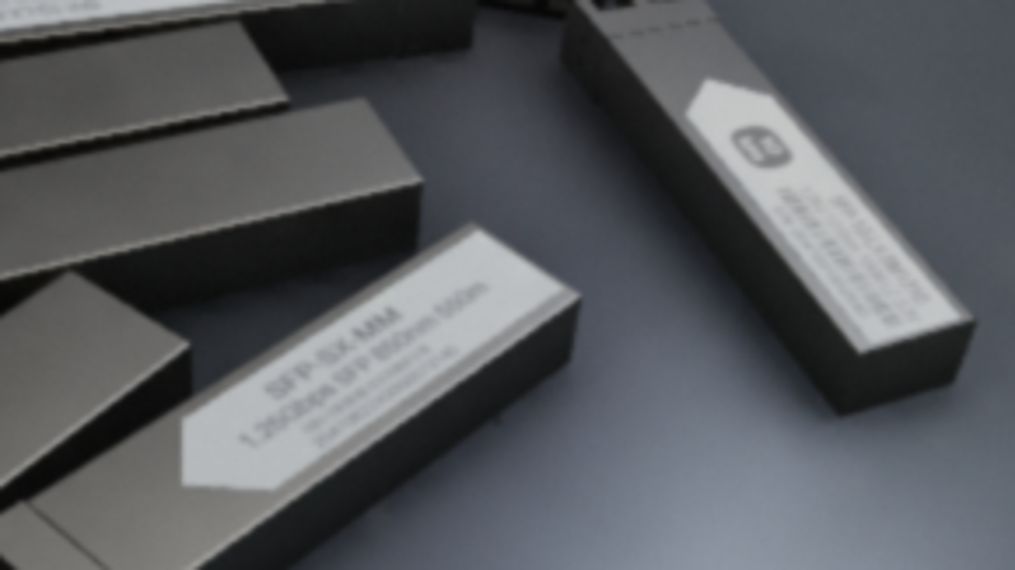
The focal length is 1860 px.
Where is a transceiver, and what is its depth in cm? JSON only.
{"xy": [873, 337], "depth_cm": 16.5}
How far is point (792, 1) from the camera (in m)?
0.216
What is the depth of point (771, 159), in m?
0.180
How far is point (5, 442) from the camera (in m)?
0.140
